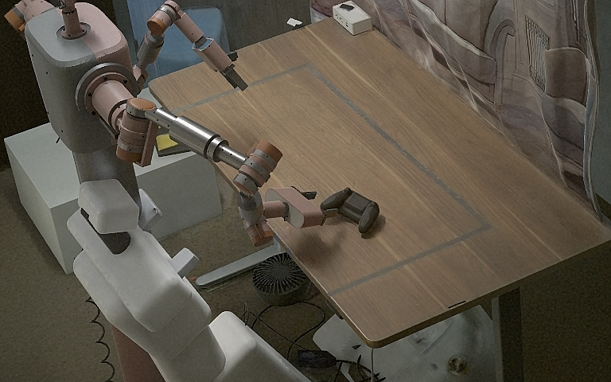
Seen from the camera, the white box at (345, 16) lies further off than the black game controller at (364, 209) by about 0.83 metres.
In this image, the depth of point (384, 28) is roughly 5.08 metres.
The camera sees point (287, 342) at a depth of 5.26 metres.
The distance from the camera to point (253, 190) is 3.72 metres.
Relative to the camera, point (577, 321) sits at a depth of 5.18 metres.
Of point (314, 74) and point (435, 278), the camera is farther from point (314, 74).
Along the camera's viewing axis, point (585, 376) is 4.97 metres out.
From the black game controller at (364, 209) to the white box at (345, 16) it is 1.03 metres.
